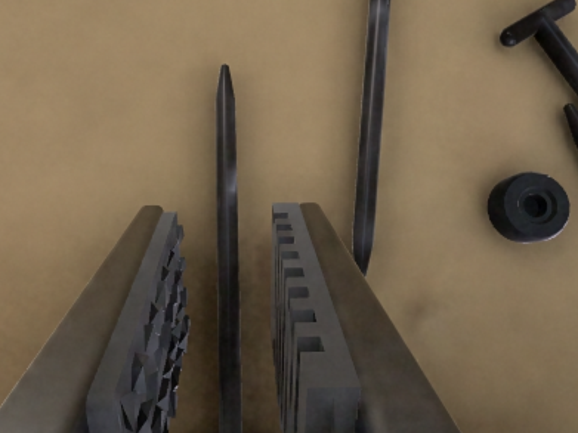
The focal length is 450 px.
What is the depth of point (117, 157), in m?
0.107
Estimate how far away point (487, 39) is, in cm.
11.0
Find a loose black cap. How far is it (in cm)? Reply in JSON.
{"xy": [528, 198], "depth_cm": 10.1}
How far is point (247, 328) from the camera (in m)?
0.101
